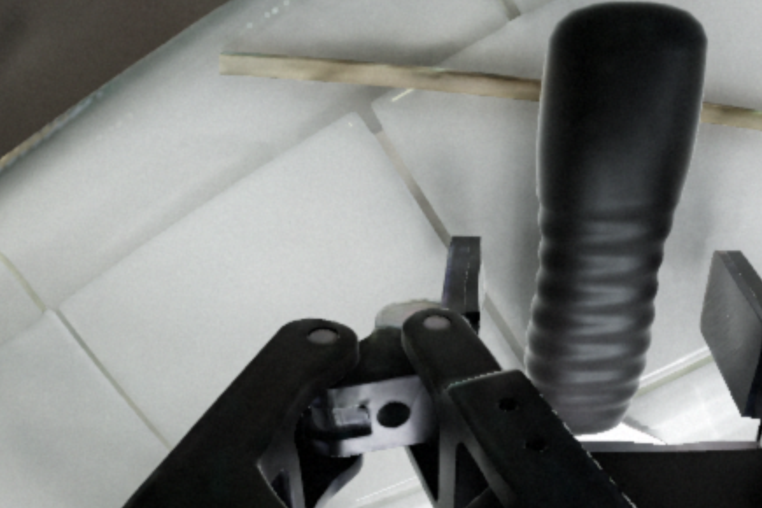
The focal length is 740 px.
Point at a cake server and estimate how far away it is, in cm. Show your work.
Location: (596, 312)
Edge pixels: (539, 212), (672, 226)
Size in pixels = sqrt((672 - 539)**2 + (226 - 212)**2) = 134 px
Real size ~ 2.6 cm
Distance = focal length * real size / size in pixels = 740 * 2.6 / 134 = 14.4 cm
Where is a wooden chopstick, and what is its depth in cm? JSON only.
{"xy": [389, 76], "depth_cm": 15.6}
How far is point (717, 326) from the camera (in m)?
0.160
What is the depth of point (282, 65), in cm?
15.5
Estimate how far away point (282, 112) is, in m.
0.165
